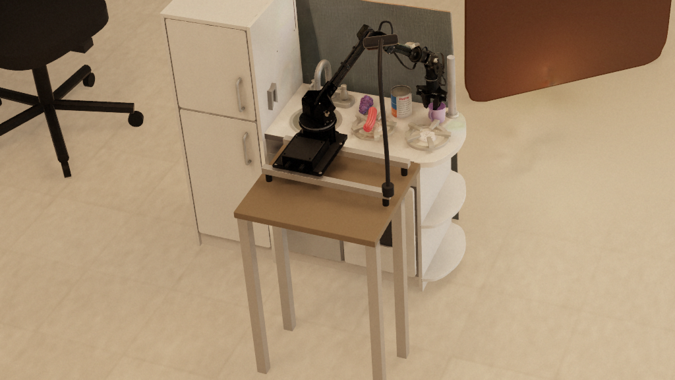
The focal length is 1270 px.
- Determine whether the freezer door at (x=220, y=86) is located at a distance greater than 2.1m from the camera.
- Yes.
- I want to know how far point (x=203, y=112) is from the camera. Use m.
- 3.85m.
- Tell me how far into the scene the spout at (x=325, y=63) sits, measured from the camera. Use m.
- 3.82m.
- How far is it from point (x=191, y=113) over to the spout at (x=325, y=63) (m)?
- 0.43m.
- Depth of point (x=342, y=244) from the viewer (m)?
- 4.08m.
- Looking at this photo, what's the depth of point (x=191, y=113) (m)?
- 3.86m.
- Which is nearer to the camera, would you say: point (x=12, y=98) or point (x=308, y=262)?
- Point (x=308, y=262).
